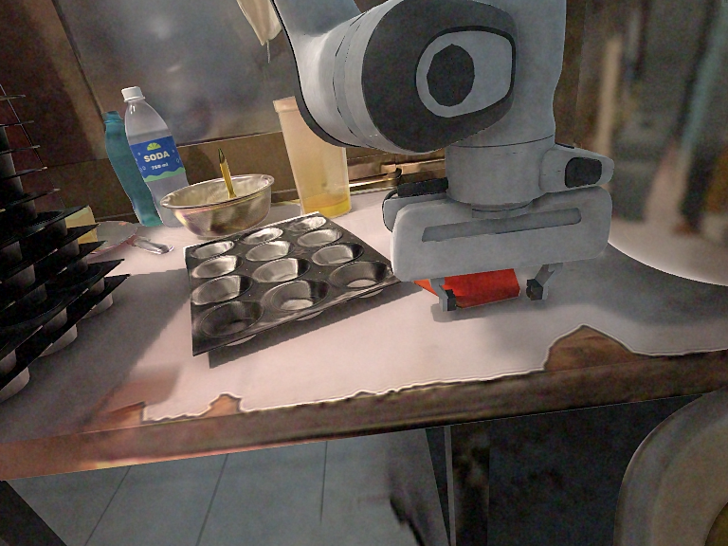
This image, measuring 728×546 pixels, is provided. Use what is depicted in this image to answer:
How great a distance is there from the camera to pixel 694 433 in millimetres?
284

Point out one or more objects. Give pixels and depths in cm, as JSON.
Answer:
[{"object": "clear water bottle", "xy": [160, 180], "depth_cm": 77.7}, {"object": "stacked muffin tray", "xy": [21, 353], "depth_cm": 40.2}, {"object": "dark muffin tray", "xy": [312, 273], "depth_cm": 48.9}]

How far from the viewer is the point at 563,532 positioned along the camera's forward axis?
2.138 feet

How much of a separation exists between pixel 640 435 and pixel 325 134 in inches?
35.54

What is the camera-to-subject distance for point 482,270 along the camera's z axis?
13.97 inches

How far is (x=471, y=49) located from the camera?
21.7 centimetres

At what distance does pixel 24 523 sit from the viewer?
529 millimetres

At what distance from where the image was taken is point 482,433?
0.426m

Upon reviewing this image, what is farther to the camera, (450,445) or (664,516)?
(450,445)

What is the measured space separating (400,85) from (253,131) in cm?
73.1

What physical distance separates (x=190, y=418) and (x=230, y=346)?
0.317ft

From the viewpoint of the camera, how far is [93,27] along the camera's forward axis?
0.760 meters

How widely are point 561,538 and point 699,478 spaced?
46.8 cm

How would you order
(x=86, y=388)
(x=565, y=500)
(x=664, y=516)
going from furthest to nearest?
1. (x=565, y=500)
2. (x=86, y=388)
3. (x=664, y=516)

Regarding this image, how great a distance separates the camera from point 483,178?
0.966 feet

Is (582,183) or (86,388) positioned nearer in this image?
(582,183)

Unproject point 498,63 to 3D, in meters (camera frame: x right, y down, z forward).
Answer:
(0.082, -0.128, 0.228)

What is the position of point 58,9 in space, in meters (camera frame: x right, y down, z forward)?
(-0.613, -0.529, 0.745)
